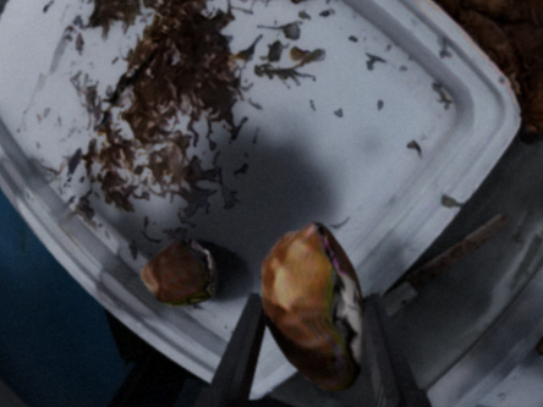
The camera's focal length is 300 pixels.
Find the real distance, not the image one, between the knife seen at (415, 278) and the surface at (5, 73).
0.418 m.

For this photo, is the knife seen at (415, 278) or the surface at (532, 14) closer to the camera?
The surface at (532, 14).

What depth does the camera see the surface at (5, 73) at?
0.203 m.

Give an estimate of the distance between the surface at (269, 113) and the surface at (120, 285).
0.167 m.

